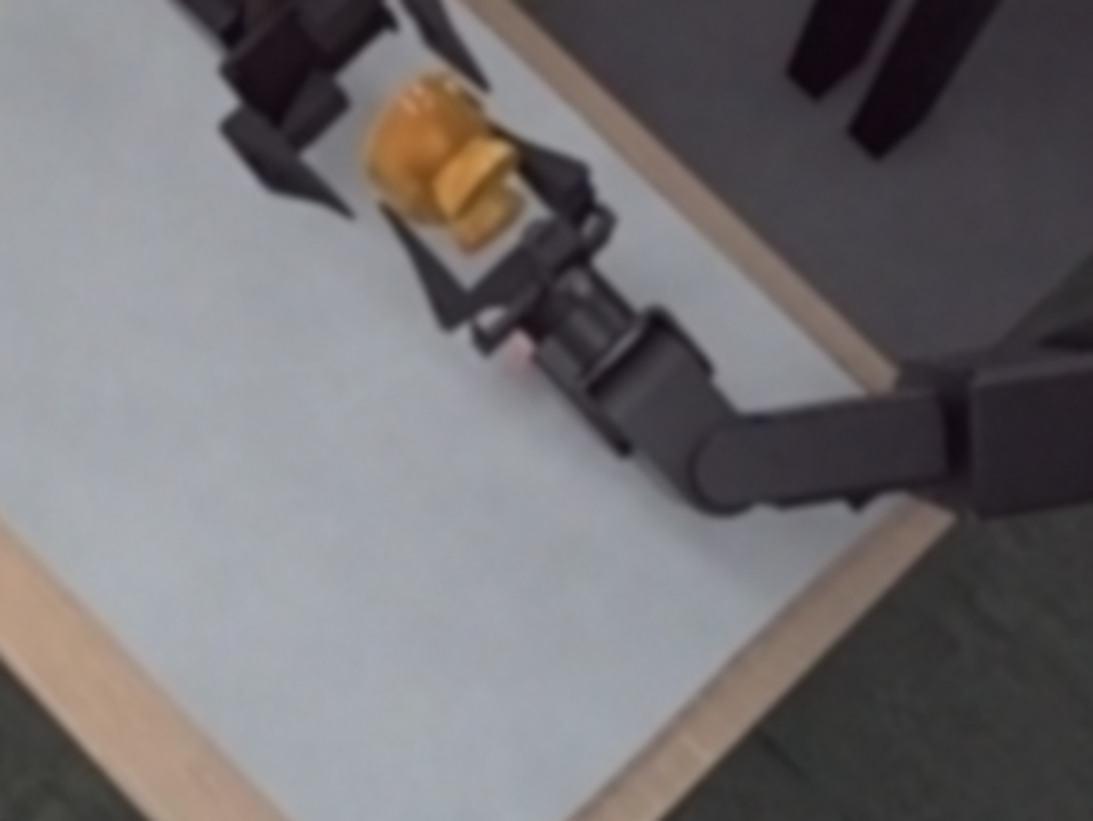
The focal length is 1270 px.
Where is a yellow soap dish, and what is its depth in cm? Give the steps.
Pixel: (410, 160)
Edges: (399, 215), (489, 125)
Apparent size = √((489 - 399)² + (215 - 125)²) = 127 px
Physical size ≈ 6.8 cm
Depth = focal length · physical size / apparent size = 1270 · 6.8 / 127 = 68.0 cm
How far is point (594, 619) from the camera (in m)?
0.863
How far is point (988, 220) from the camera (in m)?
1.367
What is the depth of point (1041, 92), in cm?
140.6
